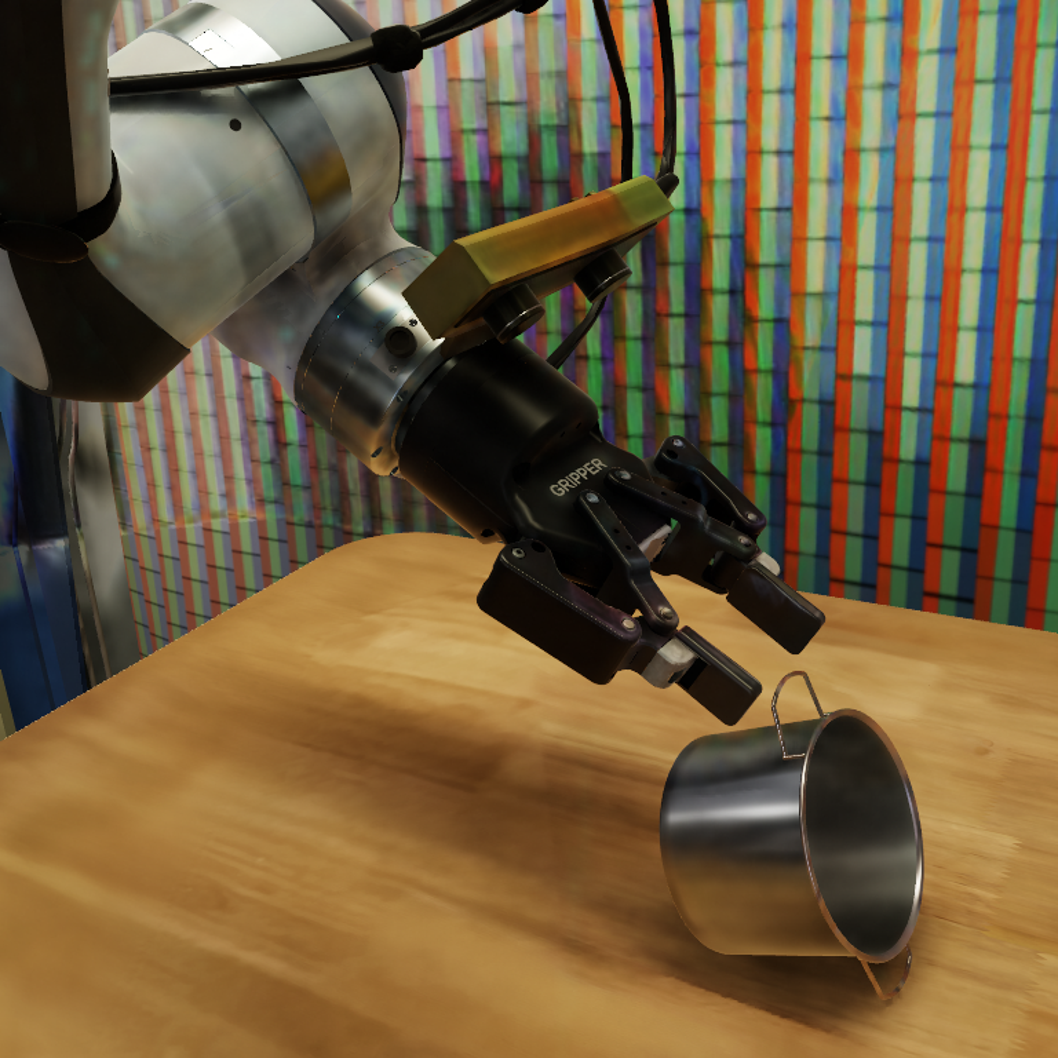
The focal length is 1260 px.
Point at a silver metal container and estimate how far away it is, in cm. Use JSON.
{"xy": [803, 869], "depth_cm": 45.8}
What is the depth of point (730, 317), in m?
1.054
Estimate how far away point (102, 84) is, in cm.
34.1
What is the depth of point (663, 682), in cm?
46.6
